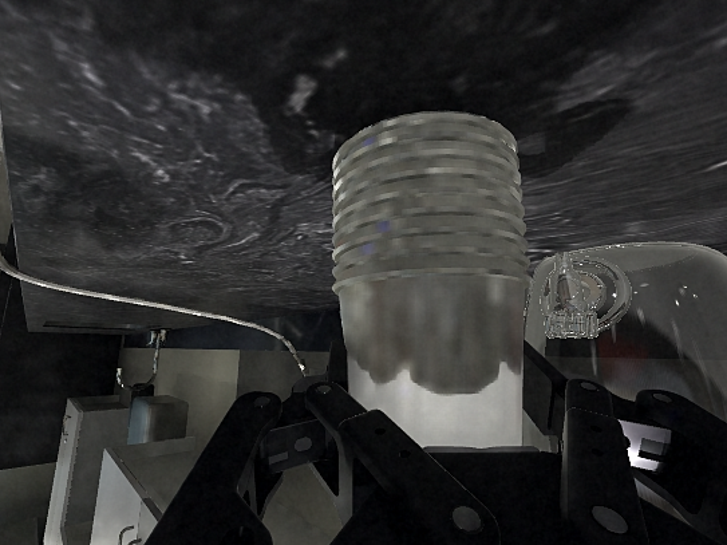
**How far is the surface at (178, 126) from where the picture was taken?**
161 millimetres

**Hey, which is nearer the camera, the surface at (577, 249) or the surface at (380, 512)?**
the surface at (380, 512)

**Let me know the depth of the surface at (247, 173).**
205 millimetres

